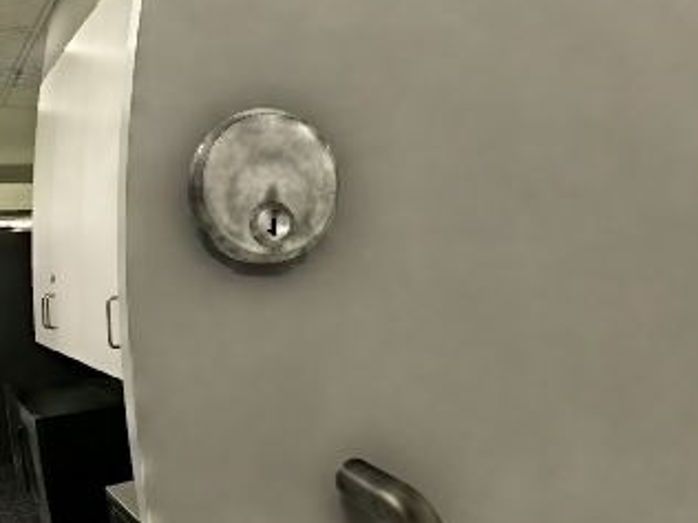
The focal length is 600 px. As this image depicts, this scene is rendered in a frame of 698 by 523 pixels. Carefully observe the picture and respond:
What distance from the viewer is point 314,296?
10.2cm

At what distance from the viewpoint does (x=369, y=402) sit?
0.107 m

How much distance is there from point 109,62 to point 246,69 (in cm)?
143.5

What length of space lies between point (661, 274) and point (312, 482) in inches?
4.33

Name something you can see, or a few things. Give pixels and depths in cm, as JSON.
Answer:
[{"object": "cabinet door", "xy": [65, 219], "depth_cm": 162.9}]

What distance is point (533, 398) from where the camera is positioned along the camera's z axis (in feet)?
0.411

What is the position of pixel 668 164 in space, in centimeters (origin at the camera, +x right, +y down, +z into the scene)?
(8.8, -3.0, 15.0)

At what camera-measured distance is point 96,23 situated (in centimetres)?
147.5

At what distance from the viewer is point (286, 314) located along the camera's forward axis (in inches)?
3.93

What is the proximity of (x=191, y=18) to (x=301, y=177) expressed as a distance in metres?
0.033

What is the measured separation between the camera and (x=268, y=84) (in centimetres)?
9.9

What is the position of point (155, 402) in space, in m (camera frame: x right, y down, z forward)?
(-0.031, 0.021, 0.089)

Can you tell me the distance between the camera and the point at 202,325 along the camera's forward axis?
0.306 feet

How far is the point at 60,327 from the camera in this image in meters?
1.701

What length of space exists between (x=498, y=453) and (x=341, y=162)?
2.73 inches

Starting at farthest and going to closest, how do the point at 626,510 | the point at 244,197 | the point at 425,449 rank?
the point at 626,510 → the point at 425,449 → the point at 244,197

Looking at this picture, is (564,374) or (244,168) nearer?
(244,168)
